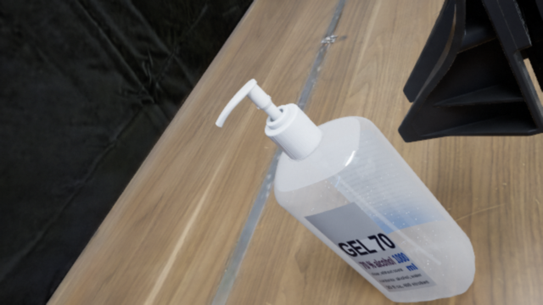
Pixel <190, 127> lies at roughly 29.9 in from the camera.
The direct distance between pixel <128, 235> and the large plastic dispenser near <362, 219> works out to 16.8 in.
Of pixel <128, 235> and the large plastic dispenser near <362, 219>, nearest the camera position is the large plastic dispenser near <362, 219>.
